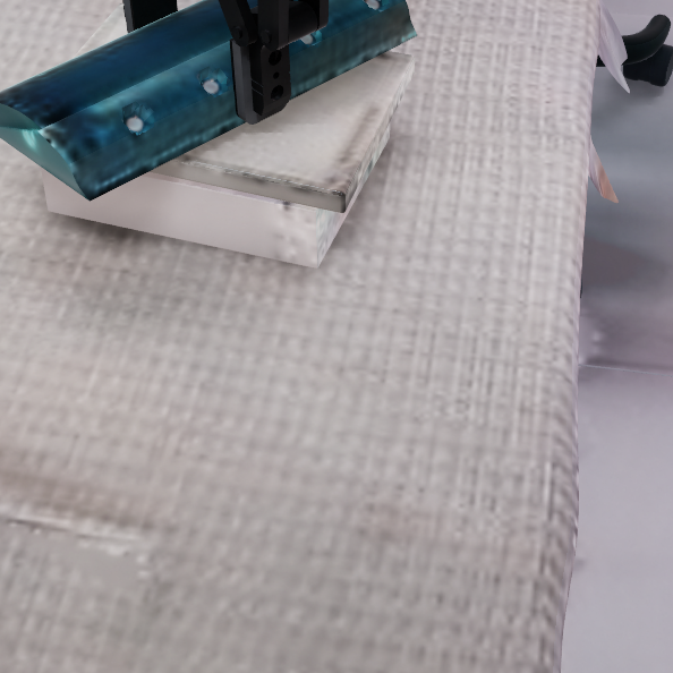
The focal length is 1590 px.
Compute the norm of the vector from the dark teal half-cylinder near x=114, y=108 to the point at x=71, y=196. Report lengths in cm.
6.7cm
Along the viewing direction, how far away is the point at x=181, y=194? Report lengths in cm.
63.6cm
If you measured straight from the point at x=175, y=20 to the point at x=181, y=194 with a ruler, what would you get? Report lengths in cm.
7.3cm
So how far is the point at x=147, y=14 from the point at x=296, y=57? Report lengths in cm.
7.0cm
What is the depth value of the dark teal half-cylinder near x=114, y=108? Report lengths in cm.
60.2cm
